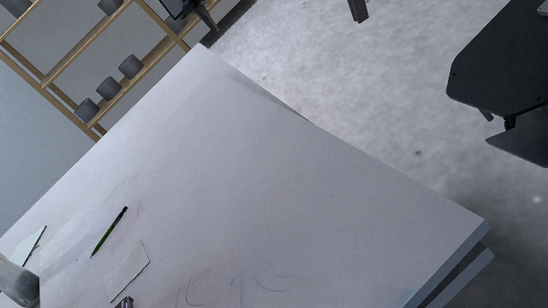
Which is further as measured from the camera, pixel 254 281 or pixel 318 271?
pixel 254 281

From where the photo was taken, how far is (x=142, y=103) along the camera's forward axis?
2641 mm

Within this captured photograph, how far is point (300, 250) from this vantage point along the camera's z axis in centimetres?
110.0

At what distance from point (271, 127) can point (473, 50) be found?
819 millimetres

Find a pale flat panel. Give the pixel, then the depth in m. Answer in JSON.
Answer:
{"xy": [21, 249], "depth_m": 2.363}

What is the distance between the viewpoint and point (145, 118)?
2.457 meters

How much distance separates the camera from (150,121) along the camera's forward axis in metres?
2.386

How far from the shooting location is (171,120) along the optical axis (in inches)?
82.42

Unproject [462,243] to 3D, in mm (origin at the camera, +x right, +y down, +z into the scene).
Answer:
(221, 105, 856)

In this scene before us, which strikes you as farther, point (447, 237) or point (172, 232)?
point (172, 232)

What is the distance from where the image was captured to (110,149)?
249.2 centimetres

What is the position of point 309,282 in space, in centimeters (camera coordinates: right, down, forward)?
(5.0, 18.0, 102.2)

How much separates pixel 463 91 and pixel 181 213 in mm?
864

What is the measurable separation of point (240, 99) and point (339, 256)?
2.763 ft

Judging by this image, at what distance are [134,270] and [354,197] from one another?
1.949ft

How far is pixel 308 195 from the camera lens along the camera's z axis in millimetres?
1202

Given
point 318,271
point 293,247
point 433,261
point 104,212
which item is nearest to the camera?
point 433,261

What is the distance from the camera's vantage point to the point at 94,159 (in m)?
2.553
